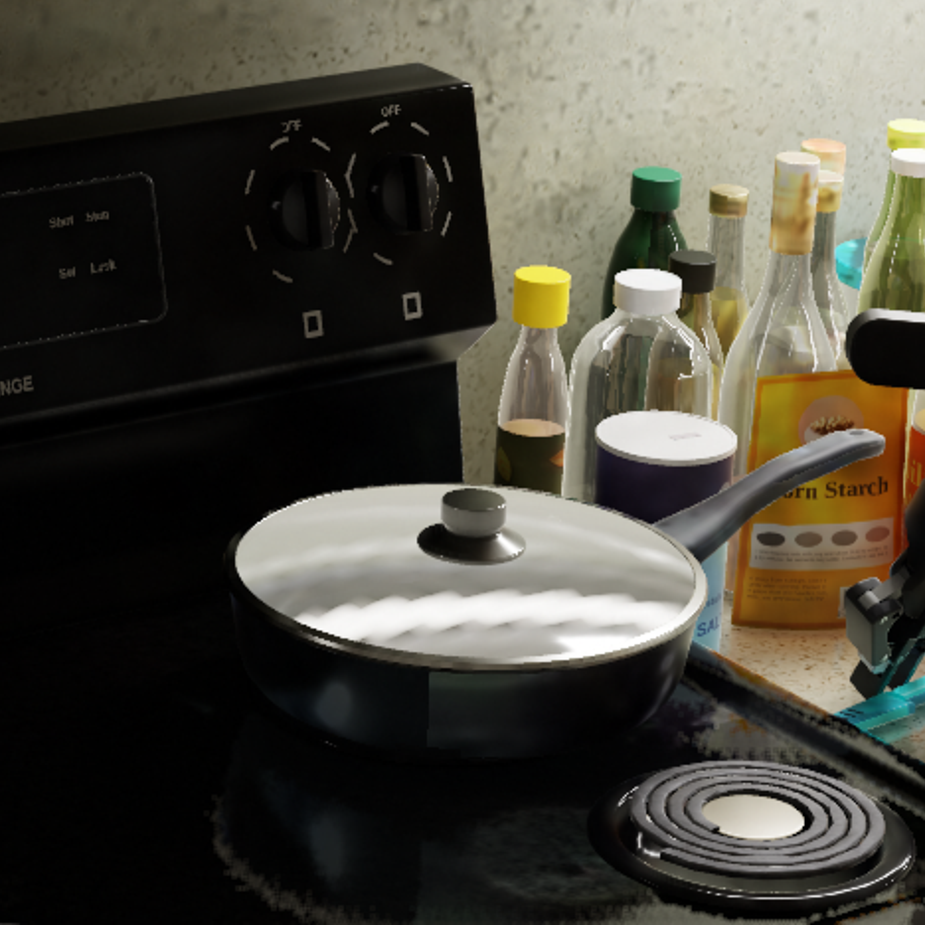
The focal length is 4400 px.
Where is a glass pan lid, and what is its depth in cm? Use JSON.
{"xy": [346, 570], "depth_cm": 244.6}
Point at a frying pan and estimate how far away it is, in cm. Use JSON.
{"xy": [615, 694], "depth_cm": 240.1}
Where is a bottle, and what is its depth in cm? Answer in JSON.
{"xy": [918, 263], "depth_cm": 284.4}
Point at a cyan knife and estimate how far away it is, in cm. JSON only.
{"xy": [906, 698], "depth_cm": 263.6}
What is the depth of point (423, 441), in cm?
274.7
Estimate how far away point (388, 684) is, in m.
2.37
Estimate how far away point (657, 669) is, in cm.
242.1
